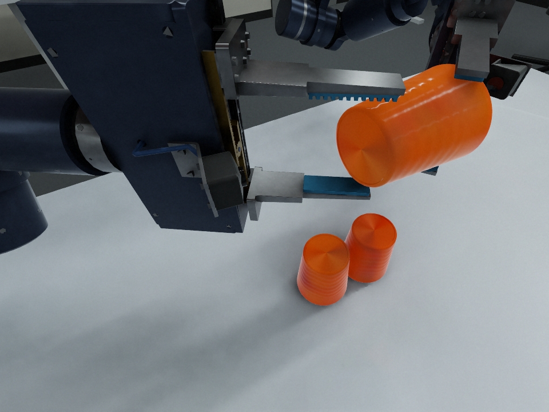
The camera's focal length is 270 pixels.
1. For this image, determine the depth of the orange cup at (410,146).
15.2 cm
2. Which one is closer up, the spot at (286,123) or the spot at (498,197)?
the spot at (498,197)
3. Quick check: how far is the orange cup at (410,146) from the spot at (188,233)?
36.7 cm
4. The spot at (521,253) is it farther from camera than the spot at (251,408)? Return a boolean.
true
